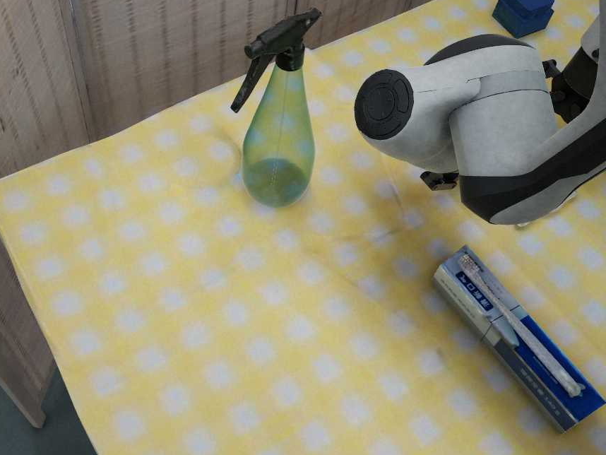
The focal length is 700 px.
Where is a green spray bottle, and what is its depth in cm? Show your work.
Position in the image: (286, 155)
Edges: (246, 132), (314, 141)
Apparent span = √((314 - 246)² + (141 - 132)²) = 69 px
True span ≈ 8.4 cm
Depth = focal length · true span / apparent span = 700 · 8.4 / 69 = 85.2 cm
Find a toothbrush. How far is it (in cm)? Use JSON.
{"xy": [467, 266], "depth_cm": 82.7}
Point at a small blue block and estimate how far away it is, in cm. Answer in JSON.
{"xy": [535, 3], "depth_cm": 111.0}
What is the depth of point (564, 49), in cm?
113.5
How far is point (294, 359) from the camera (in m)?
0.811
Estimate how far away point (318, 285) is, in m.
0.868
